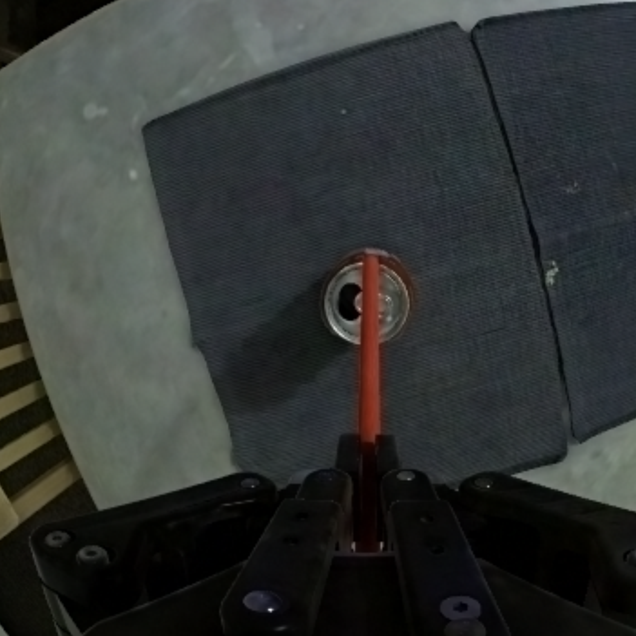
Q1. The dark blue cloth at <587, 87>: still ahead of the fingertips after they advance 600 mm in the direction they face?
A1. nope

Q2. How far left or right should I steer the arm to line up with the dark blue cloth at <587, 87>, in millimeters?
A2. right 214

